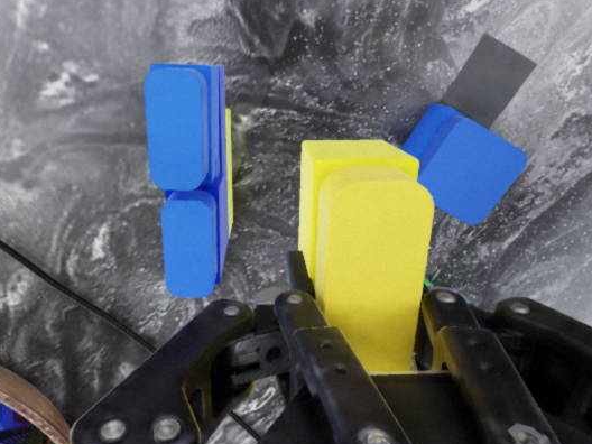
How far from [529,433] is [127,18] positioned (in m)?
0.348

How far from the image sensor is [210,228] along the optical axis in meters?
0.238

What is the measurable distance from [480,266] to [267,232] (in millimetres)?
194

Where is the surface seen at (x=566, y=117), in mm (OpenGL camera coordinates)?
(210, 81, -366)

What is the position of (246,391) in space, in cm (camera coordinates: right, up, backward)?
(-1.4, -4.9, -12.2)

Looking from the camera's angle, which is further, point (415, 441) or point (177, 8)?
point (177, 8)

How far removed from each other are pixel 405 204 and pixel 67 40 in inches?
12.40

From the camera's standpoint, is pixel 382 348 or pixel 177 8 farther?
pixel 177 8

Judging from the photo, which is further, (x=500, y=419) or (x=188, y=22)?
(x=188, y=22)

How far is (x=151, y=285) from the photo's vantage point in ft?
1.295

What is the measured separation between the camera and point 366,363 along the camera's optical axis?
0.439 feet

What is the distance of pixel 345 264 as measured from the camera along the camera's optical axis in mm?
122

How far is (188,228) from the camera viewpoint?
9.32 inches

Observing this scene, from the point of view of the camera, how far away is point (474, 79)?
352 mm

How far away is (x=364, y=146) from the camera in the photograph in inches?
6.14

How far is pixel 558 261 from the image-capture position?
0.409m

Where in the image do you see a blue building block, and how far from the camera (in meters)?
(173, 149), 0.221 meters
